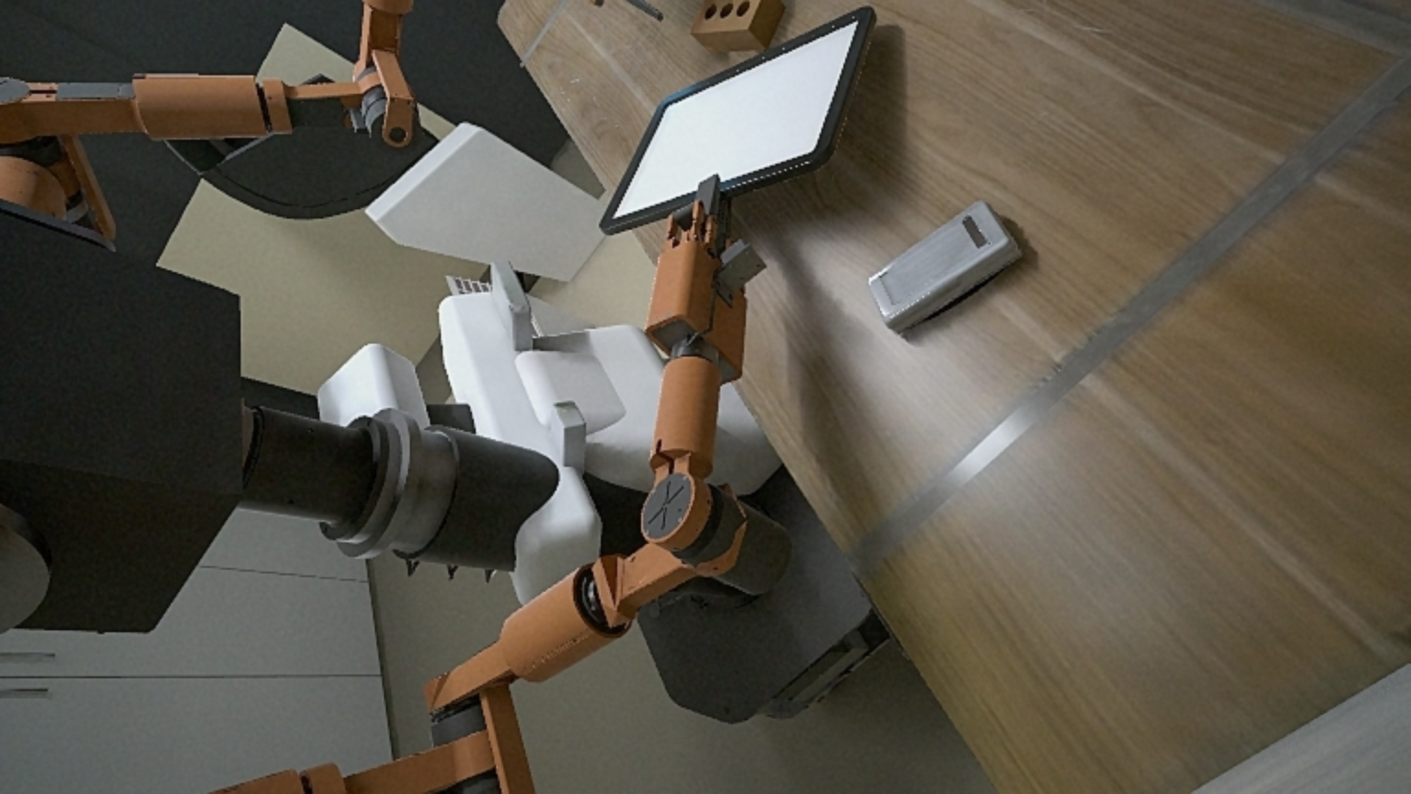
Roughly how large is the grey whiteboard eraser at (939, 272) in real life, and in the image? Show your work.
Real size ≈ 11.1 cm
Endpoints: (880, 314), (1006, 226)
Apparent size = √((1006 − 880)² + (314 − 226)²) = 154 px
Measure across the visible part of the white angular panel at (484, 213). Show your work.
Real size ≈ 61.3 cm
Endpoints: (411, 168), (578, 271)
Apparent size = √((578 − 411)² + (271 − 168)²) = 196 px
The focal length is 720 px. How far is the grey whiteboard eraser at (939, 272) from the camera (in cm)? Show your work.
Depth = focal length × real size / apparent size = 720 × 11.1 / 154 = 51.9 cm
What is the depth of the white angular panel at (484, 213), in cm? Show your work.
Depth = focal length × real size / apparent size = 720 × 61.3 / 196 = 225.2 cm
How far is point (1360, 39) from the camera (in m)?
0.441
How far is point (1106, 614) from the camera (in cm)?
44.4
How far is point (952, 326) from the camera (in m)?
0.565
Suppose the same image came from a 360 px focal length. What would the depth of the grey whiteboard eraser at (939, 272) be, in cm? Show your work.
Depth = focal length × real size / apparent size = 360 × 11.1 / 154 = 25.9 cm
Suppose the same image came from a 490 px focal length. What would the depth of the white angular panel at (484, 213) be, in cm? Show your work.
Depth = focal length × real size / apparent size = 490 × 61.3 / 196 = 153.2 cm
